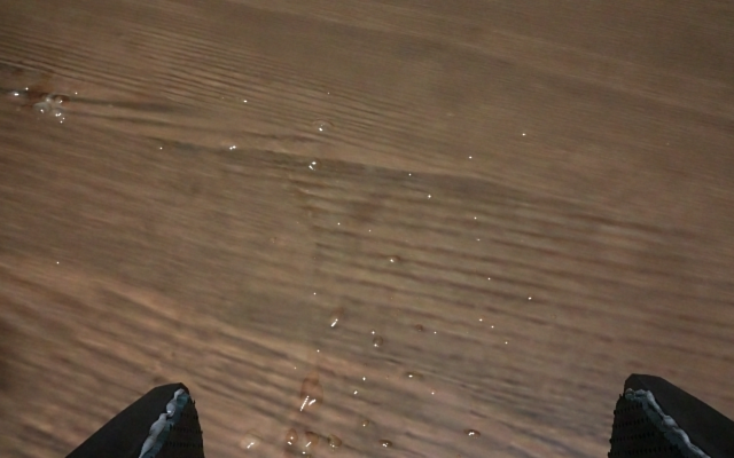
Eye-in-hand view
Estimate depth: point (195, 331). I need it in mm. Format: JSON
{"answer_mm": 365}
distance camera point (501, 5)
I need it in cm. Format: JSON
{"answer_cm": 52.1}
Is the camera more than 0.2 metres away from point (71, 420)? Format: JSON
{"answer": true}
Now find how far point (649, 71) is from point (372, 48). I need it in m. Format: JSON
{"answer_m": 0.155}
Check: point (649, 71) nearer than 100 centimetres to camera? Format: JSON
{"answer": true}
